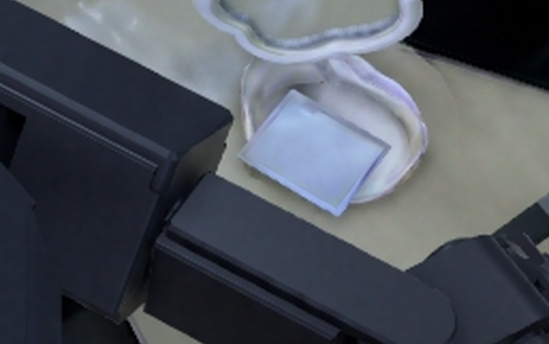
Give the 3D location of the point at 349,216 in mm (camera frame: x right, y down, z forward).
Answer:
(58, 35, 1266)

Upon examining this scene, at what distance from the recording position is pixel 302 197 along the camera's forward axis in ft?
4.19

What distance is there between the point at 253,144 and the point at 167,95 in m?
0.44

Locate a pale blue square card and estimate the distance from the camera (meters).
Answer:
[336, 146], 1.287 meters

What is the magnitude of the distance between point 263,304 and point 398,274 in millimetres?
68

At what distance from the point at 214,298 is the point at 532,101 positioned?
56.6 centimetres

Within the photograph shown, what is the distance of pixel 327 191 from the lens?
1263 millimetres

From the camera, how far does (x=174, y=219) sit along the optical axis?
0.81 m

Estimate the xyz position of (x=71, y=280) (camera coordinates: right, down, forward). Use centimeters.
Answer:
(-10.0, 5.4, 82.7)

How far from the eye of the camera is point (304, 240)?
812 millimetres

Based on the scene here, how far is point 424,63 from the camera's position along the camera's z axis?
4.385 ft

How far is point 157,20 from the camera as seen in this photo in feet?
4.49

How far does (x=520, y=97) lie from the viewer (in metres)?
1.32

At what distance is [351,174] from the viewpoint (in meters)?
1.27
